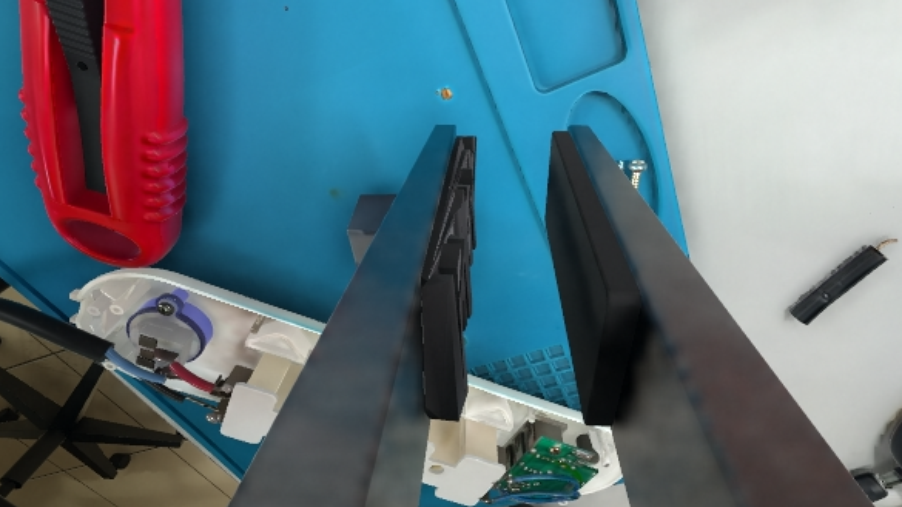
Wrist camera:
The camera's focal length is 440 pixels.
**How far are the gripper fingertips from the black cable offcut located at (x=871, y=258), in cm? Leave out the unit.**
14.0

**distance left right from fingers to the spot at pixel (x=20, y=261), in cm? Leave out the unit. Count right as positive.**
-17.1

**side-to-side offset of the spot at pixel (x=637, y=107) from fingertips
I need it in cm. Leave out the unit. Positive means right.**
+3.7

**Depth estimate for the spot at pixel (x=20, y=261), please. I need it in cm. Leave out the unit.**
15.7

